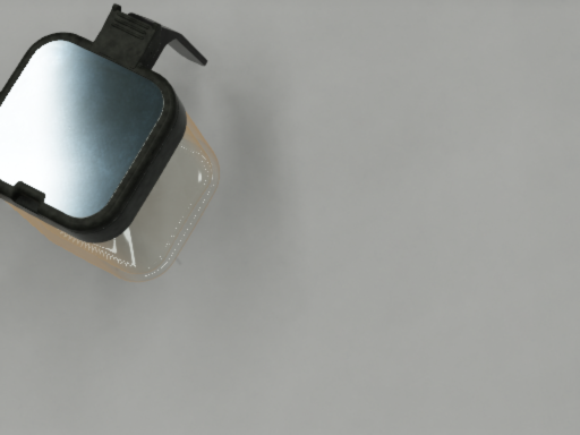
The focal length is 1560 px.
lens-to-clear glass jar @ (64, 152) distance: 644 mm.
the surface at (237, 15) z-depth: 749 mm.
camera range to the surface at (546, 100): 704 mm.
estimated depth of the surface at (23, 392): 710 mm.
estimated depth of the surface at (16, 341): 719 mm.
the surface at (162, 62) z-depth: 749 mm.
